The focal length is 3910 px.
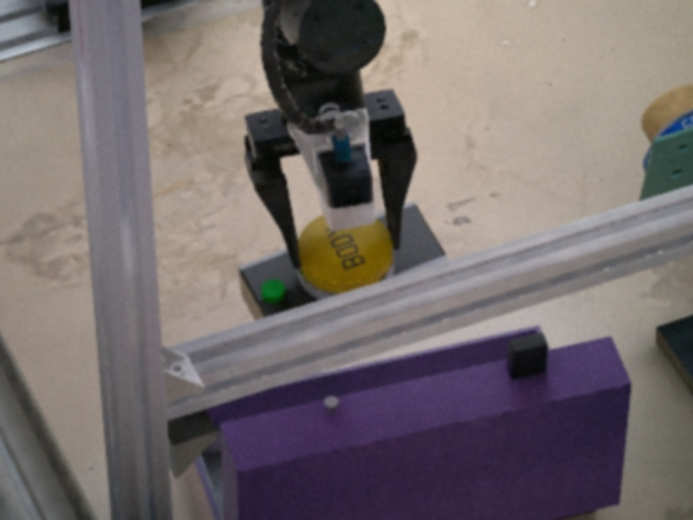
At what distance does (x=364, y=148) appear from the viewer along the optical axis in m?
2.508

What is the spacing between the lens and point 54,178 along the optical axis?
9.641 ft

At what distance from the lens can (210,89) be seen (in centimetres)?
300.5

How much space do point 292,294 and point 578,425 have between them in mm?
221

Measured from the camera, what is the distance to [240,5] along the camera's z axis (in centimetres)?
307.3

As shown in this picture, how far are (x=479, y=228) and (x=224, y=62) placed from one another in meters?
0.268

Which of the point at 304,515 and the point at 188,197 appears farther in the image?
the point at 188,197

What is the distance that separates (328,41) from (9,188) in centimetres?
52.3

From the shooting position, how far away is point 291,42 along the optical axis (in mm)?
2509

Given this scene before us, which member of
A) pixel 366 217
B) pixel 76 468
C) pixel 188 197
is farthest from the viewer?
pixel 188 197

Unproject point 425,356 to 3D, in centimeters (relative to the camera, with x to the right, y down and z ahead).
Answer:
(5.5, 6.7, 272.5)

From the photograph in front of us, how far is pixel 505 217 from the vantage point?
2.900 metres

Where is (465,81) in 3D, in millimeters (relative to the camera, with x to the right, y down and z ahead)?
(92, -137, 3006)

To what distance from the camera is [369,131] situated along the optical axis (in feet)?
8.437

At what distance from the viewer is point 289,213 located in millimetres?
2587

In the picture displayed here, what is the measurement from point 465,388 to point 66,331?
41.4cm
